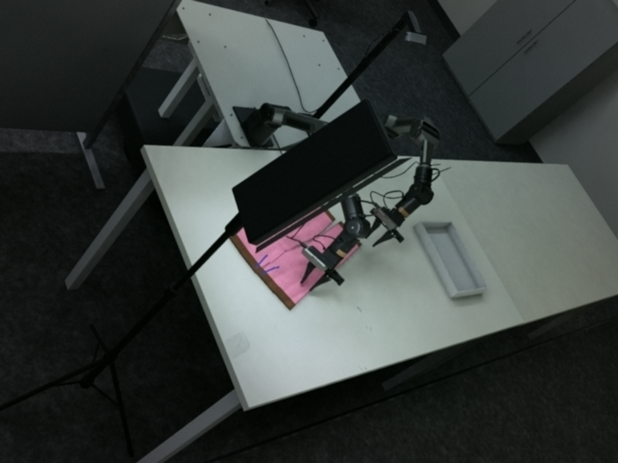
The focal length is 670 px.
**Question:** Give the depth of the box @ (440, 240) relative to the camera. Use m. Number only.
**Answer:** 2.56

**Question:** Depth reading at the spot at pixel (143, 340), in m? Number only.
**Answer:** 2.44

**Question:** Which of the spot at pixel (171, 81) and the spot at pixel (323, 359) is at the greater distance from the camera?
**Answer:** spot at pixel (171, 81)

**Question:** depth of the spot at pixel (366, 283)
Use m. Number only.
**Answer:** 2.16

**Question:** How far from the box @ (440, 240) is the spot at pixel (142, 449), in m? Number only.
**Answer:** 1.31

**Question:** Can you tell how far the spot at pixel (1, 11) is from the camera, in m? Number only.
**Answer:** 1.98

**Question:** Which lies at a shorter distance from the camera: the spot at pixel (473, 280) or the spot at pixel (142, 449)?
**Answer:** spot at pixel (142, 449)

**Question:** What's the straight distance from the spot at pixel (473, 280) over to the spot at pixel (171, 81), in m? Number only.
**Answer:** 1.59

